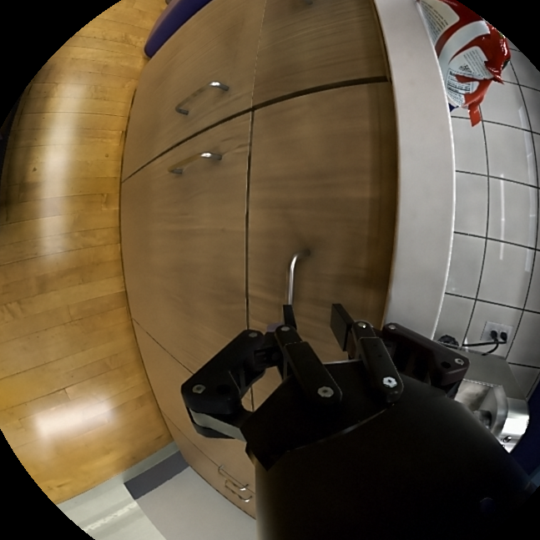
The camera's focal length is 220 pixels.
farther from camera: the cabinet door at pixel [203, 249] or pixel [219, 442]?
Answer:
Pixel [219, 442]
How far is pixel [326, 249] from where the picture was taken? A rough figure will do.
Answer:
Approx. 0.19 m
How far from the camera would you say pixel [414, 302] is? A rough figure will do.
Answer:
Approx. 0.12 m
